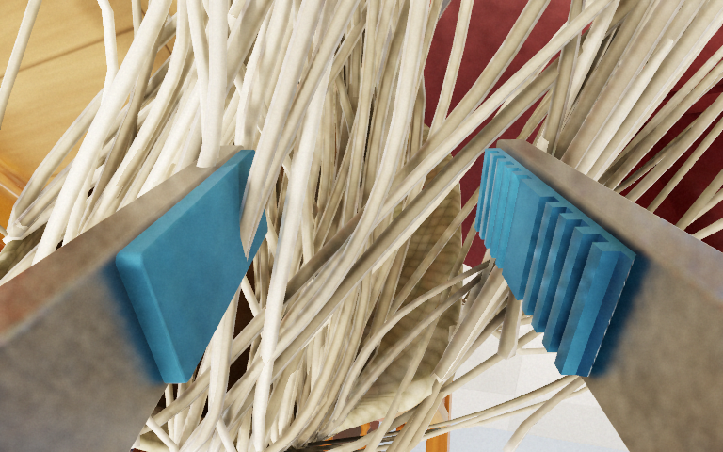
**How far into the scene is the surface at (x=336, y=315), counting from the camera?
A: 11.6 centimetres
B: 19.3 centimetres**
A: 11.6 centimetres

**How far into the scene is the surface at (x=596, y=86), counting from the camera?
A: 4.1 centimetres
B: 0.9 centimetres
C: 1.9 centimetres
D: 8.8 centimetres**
D: 8.8 centimetres

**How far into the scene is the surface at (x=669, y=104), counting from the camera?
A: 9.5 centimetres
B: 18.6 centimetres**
A: 9.5 centimetres

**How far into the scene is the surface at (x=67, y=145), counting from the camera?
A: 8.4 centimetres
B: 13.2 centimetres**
B: 13.2 centimetres

